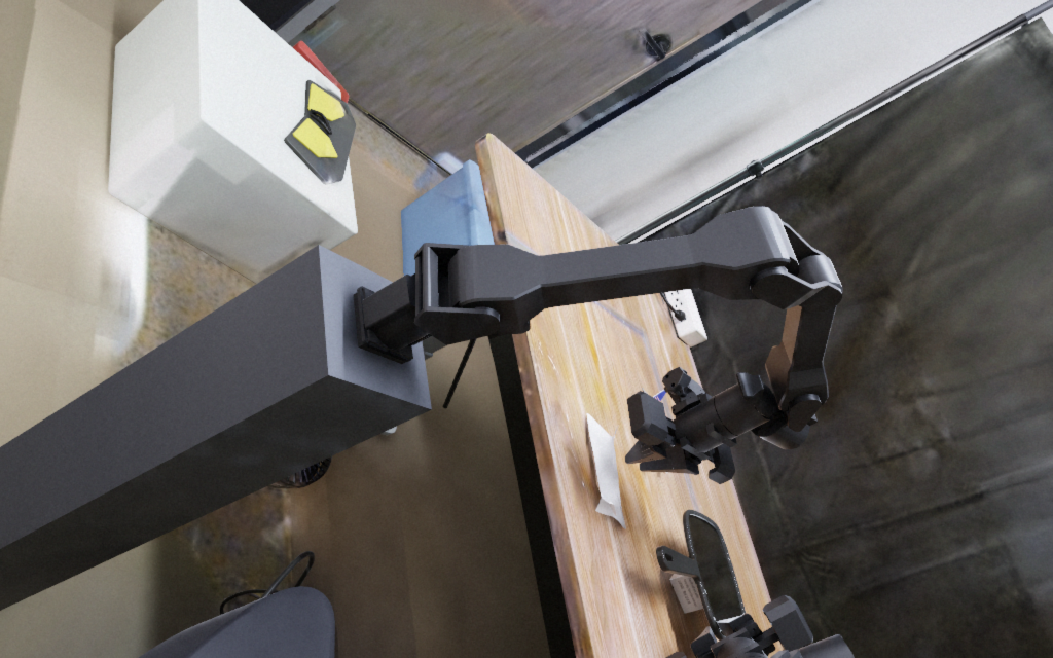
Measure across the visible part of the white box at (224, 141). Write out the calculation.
True size ≈ 70.5 cm
Edge pixels: (116, 46), (340, 243)
Apparent size = sqrt((340 - 116)^2 + (243 - 46)^2) = 298 px
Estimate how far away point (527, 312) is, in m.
0.705
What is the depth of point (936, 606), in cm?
131.1
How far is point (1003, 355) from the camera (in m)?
1.379
